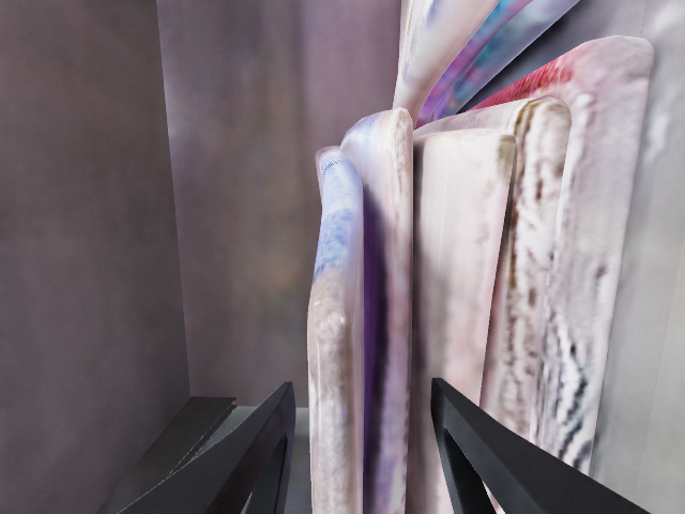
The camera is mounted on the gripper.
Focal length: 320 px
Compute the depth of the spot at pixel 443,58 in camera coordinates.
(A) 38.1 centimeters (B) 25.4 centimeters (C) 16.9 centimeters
C
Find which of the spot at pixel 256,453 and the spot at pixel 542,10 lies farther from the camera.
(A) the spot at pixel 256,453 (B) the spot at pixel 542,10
B
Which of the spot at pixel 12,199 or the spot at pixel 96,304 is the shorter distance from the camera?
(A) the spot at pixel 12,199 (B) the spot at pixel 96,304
A
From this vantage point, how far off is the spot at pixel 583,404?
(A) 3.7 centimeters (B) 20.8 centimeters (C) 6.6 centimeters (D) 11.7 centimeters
D
